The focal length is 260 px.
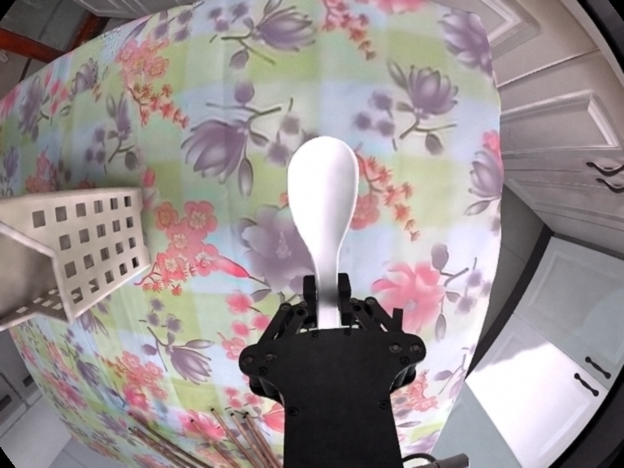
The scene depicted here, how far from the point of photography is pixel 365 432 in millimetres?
77

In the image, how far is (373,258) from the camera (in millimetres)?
215

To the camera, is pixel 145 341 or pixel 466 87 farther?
pixel 145 341

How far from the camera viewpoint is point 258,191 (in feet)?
0.663

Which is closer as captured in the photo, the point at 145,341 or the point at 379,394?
the point at 379,394

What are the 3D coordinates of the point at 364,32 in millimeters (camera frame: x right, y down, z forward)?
(45, -174, 174)

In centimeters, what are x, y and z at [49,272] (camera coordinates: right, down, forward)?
(-22.1, 3.3, 13.8)

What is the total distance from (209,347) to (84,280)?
0.145 meters

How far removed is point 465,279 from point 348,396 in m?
0.189

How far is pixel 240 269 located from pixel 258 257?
20 mm

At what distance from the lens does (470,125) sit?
7.54 inches

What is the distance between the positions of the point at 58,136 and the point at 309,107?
29.0cm

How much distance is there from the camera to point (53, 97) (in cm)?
17.1

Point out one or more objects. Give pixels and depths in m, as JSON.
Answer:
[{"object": "white spoon", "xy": [312, 206], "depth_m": 0.146}, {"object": "cream utensil holder", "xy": [70, 229], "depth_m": 0.112}, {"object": "brown chopstick", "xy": [251, 444], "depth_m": 0.262}]

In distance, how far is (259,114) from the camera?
189 millimetres

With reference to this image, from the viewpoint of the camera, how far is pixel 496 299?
40.32 inches

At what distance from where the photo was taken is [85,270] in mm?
125

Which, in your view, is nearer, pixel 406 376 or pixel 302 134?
pixel 406 376
